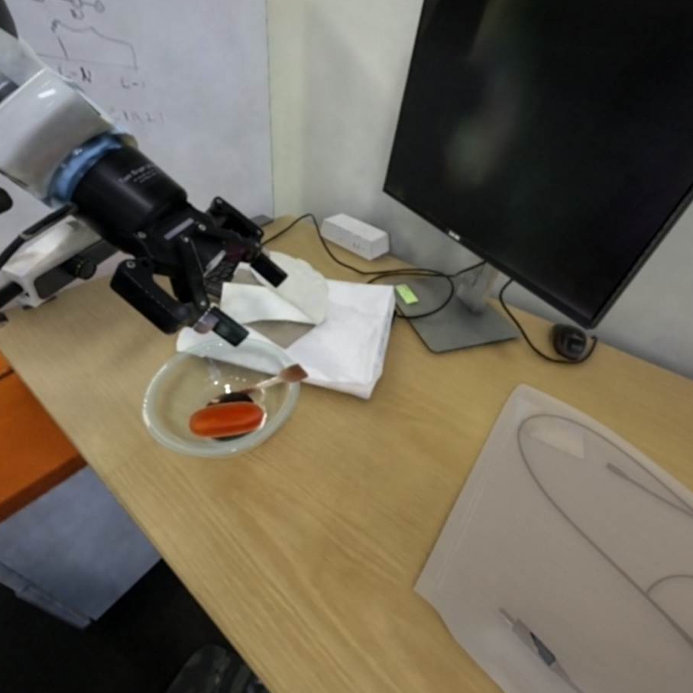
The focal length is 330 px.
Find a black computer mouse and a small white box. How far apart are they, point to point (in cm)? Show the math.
Black computer mouse: pixel (567, 344), depth ≈ 61.5 cm
Small white box: pixel (335, 231), depth ≈ 88.4 cm
Offset across the image ≈ 52.4 cm
Depth offset = 88.4 − 61.5 = 26.9 cm
Distance = √(offset across the image² + depth offset²) = √(52.4² + 26.9²) = 58.9 cm
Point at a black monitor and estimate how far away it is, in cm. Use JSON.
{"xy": [630, 70], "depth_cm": 33.8}
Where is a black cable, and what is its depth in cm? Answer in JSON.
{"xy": [414, 317], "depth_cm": 65.3}
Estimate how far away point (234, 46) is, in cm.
74.0
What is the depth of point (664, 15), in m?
0.311
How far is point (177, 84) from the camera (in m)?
0.681
